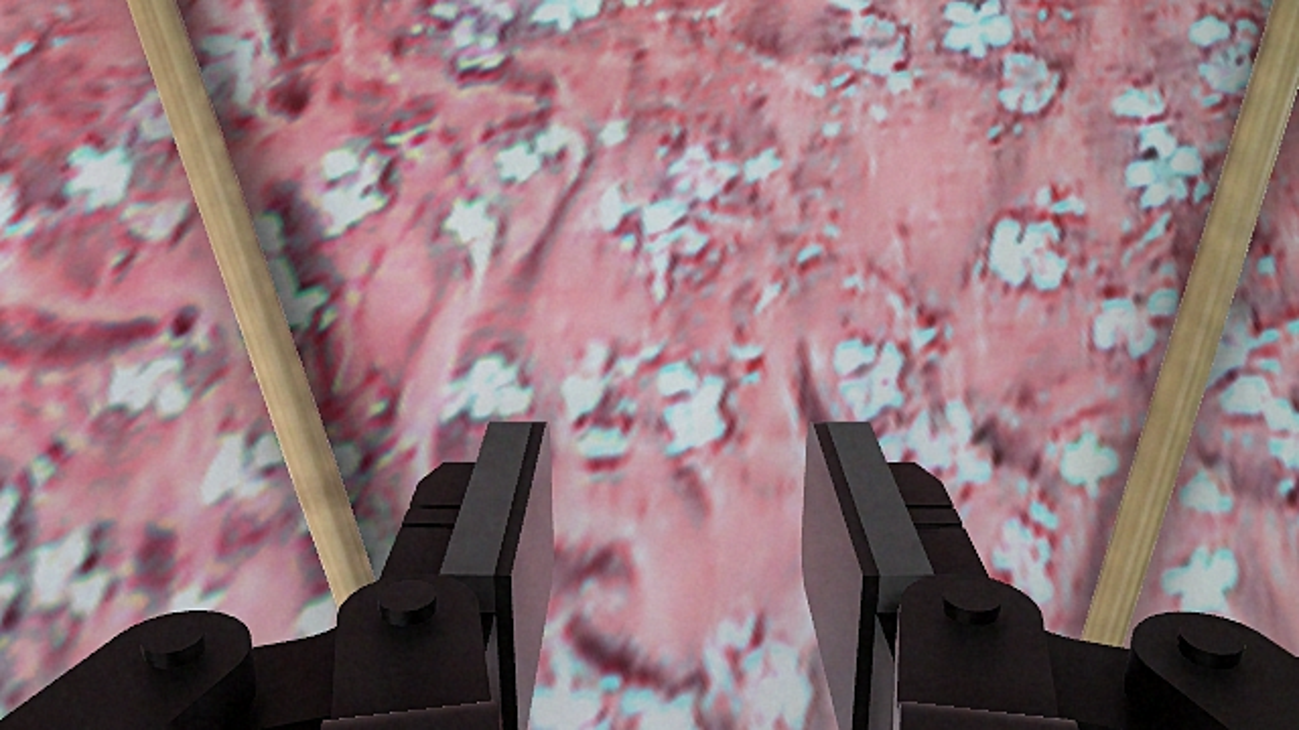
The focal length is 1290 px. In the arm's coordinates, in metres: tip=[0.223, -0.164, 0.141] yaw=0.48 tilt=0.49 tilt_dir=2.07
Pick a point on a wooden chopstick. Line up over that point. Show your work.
Wooden chopstick: pixel (1271, 84)
Spot straight below the gripper: (674, 512)
Gap right in the image ≈ 0.095 m
Gap up in the image ≈ 0.069 m
Image right, in the arm's axes = (cos(yaw), sin(yaw)) = (cos(0.48), sin(0.48)) = (0.887, 0.462)
Image up, in the arm's axes = (-sin(yaw), cos(yaw)) = (-0.462, 0.887)
Move = gap right × image right + gap up × image up = 0.095 × (0.887, 0.462) + 0.069 × (-0.462, 0.887) = (0.052, 0.105) m
Goal = tip + move = (0.223, -0.164) + (0.052, 0.105) = (0.275, -0.059) m
Distance to move = √(0.052² + 0.105²) = 0.117 m
Lined up before moving (within 0.02 m)? 0.117 ≥ 0.02, so no
